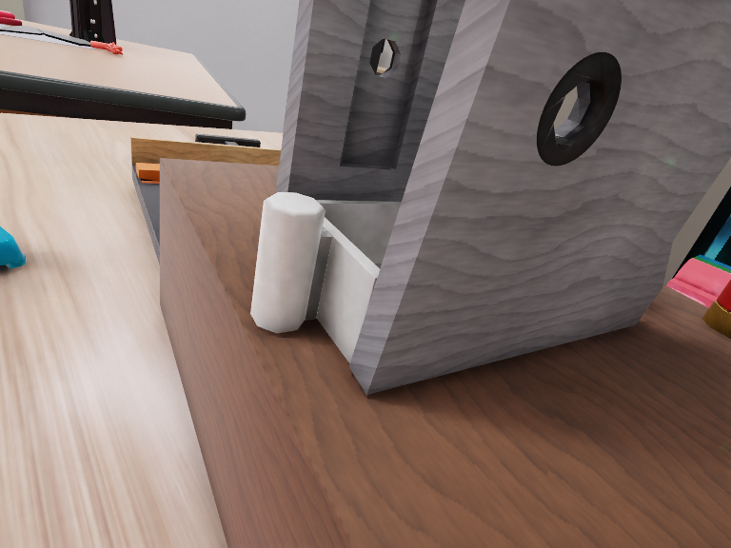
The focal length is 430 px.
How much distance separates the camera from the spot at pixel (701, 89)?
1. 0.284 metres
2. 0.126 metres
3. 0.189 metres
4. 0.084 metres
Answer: 4
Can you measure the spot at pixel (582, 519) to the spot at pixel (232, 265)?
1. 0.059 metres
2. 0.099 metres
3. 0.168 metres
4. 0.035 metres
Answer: 2
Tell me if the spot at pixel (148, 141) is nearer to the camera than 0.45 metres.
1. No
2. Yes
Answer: 2
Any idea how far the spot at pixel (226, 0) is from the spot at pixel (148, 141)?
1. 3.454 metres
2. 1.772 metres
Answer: 2
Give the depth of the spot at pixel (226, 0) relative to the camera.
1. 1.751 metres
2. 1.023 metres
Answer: 1
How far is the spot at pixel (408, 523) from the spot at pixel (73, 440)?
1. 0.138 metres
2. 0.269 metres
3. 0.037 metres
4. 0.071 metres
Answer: 1
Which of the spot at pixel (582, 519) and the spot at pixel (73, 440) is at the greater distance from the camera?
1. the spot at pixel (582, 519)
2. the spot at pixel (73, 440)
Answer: 2
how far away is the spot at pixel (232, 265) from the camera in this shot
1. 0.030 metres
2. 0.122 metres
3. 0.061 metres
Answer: 2
